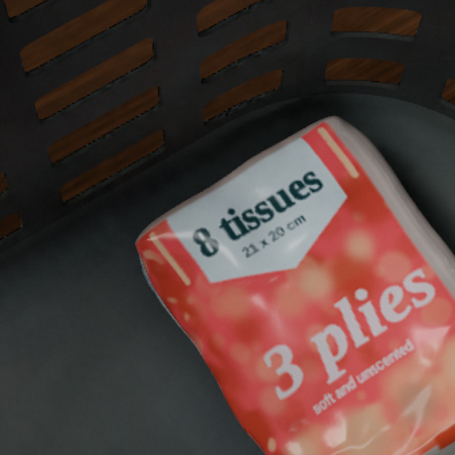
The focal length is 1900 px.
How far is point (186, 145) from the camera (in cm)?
41.4
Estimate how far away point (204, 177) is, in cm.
42.8
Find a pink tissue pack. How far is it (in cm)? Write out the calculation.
Position in the image: (381, 400)
Endpoints: (222, 394), (448, 246)
Size in the image = sqrt((448 - 222)^2 + (394 - 246)^2) = 270 px
True size: about 5.7 cm
Distance from the camera = focal length * true size / size in the image = 1900 * 5.7 / 270 = 40.1 cm
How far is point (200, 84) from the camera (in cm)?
38.8
